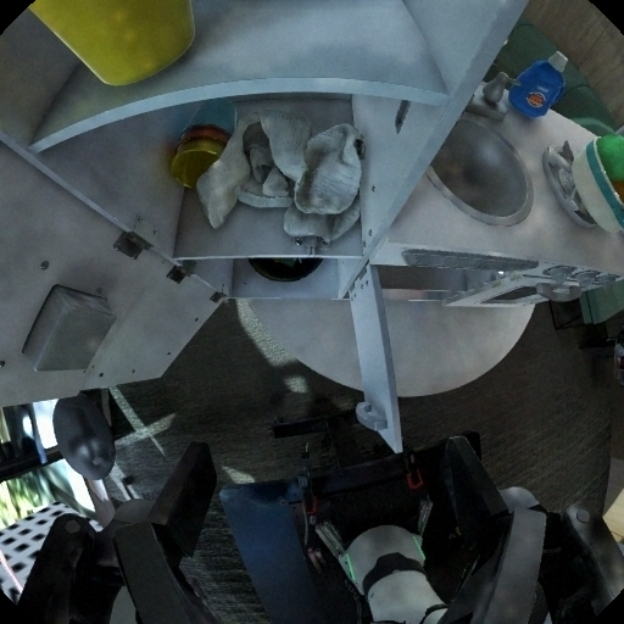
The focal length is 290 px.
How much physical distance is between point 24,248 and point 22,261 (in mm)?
12

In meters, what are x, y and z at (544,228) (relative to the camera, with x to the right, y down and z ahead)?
(0.278, -0.100, 0.255)

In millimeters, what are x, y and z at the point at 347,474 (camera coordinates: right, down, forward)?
(75, 337, 527)

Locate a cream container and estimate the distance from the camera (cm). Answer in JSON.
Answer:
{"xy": [600, 193], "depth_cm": 19.7}

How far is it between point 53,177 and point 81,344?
6.90 inches

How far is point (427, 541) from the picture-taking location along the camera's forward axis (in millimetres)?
489

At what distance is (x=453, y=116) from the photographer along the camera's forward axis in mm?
105

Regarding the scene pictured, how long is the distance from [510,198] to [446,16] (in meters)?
0.289

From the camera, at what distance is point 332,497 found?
507 mm

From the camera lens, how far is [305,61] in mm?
95

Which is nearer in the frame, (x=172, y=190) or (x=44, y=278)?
(x=44, y=278)

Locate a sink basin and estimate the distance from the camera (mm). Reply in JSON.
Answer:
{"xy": [471, 180], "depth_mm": 326}

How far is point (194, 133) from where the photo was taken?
0.274 metres

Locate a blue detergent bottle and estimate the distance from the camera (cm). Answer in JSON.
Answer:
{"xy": [544, 92], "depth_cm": 22.2}

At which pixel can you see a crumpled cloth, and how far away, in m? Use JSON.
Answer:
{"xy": [263, 162], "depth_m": 0.309}

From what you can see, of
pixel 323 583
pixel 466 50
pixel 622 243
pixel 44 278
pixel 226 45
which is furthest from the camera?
pixel 323 583

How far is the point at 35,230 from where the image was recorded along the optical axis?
0.465 ft

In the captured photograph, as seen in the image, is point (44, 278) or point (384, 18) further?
point (44, 278)

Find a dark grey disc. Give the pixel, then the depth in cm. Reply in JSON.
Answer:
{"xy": [94, 440], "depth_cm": 96.6}

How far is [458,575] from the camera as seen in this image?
0.479m

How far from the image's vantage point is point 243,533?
50.0cm

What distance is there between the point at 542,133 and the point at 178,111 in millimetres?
530
